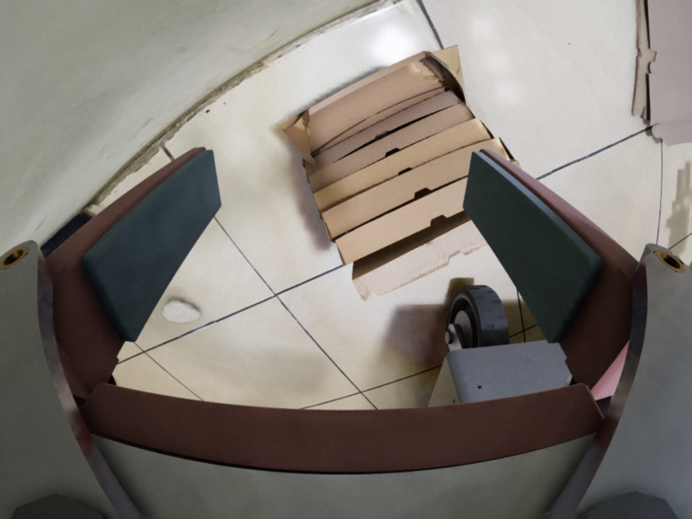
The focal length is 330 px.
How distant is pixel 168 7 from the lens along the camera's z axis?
0.086 meters

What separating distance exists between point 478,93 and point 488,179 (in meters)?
0.388

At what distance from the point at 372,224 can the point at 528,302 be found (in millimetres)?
219

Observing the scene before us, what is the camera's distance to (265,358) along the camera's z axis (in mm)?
656

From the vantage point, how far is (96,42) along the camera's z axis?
7.2cm

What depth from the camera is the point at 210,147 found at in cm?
41.3

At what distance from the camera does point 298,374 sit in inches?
27.02

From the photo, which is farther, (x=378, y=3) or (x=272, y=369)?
(x=272, y=369)

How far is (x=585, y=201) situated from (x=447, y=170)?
39.5cm

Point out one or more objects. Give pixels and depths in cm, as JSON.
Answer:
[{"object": "cardboard box", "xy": [366, 205], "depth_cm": 28.1}]

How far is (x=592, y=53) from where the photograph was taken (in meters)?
0.324

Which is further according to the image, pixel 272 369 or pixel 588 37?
pixel 272 369

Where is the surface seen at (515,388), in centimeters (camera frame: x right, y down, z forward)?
(18.2, 13.8, 29.6)

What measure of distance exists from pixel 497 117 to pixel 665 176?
0.452m

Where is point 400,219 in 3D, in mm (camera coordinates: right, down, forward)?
(46, -34, 270)

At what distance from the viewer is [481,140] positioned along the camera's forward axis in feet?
0.874

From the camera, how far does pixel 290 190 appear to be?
1.492 ft

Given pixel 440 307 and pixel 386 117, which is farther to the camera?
pixel 440 307
